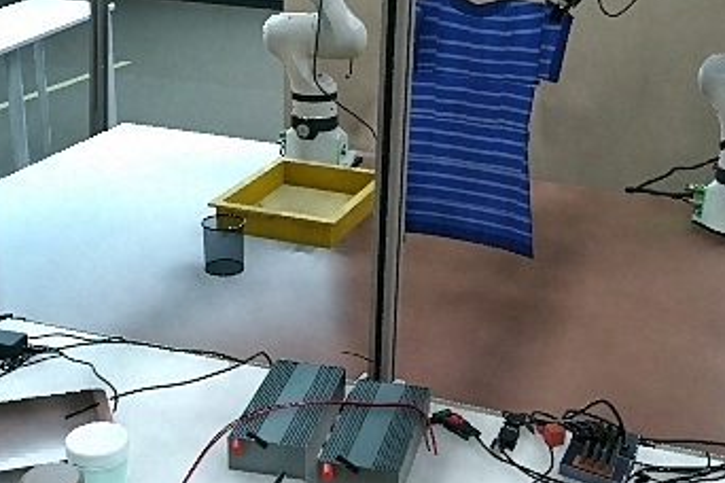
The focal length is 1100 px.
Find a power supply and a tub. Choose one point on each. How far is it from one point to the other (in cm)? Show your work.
Power supply: pixel (359, 435), depth ≈ 158.0 cm
Tub: pixel (285, 189), depth ≈ 270.4 cm
Offset across the image ≈ 45.1 cm
Depth offset = 270.4 - 158.0 = 112.4 cm
Distance = sqrt(offset across the image^2 + depth offset^2) = sqrt(45.1^2 + 112.4^2) = 121.1 cm
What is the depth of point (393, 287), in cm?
175.1
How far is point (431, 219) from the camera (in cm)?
219.9
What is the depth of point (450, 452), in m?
1.649
